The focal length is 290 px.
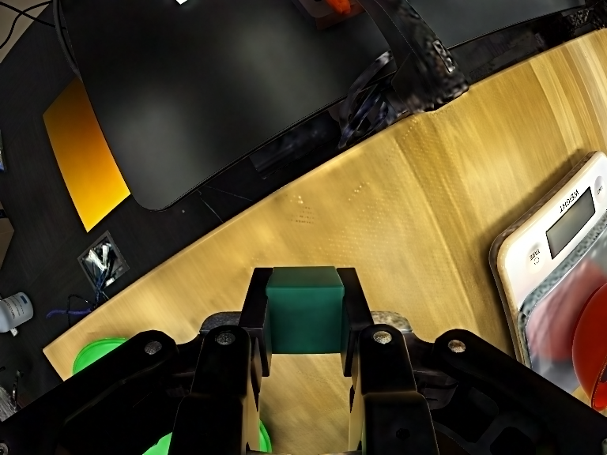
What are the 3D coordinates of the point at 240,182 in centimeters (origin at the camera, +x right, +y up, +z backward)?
(-19.3, 14.0, -86.2)

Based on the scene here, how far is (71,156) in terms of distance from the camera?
839 millimetres

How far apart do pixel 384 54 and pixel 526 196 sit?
131 mm

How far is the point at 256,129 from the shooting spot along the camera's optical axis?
14.5cm

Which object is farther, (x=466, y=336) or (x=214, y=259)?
(x=214, y=259)

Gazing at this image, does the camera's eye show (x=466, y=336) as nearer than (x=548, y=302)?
Yes

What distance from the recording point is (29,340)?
0.973m

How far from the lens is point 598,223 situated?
13.5cm

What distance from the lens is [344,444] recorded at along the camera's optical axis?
181 millimetres

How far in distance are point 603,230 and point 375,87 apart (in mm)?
200

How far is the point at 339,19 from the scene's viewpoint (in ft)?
0.435

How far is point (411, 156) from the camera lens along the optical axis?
0.490 ft

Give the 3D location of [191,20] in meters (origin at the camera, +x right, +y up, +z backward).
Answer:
(-0.068, 0.127, -0.134)

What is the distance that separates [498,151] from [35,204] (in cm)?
148.8

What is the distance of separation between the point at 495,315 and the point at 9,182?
1.716 metres

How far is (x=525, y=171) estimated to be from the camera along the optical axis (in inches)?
5.89

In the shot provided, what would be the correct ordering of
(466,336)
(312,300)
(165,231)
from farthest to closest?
(165,231)
(312,300)
(466,336)

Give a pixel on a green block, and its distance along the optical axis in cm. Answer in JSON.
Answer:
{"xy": [310, 294], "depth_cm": 8.9}

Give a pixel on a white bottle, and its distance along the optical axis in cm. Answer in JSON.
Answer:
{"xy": [13, 314], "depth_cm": 79.3}
